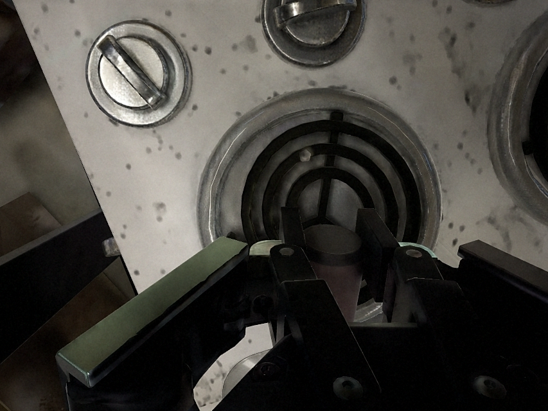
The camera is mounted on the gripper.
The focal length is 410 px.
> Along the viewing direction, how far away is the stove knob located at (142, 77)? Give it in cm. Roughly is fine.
Approximately 20 cm.
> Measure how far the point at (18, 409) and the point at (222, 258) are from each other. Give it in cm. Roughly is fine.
Approximately 68 cm.
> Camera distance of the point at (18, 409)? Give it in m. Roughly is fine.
Approximately 0.61 m.
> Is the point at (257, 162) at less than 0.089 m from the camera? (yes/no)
No.
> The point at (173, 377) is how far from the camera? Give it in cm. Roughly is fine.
Approximately 8 cm.
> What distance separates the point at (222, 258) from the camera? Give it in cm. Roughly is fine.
Approximately 11 cm.
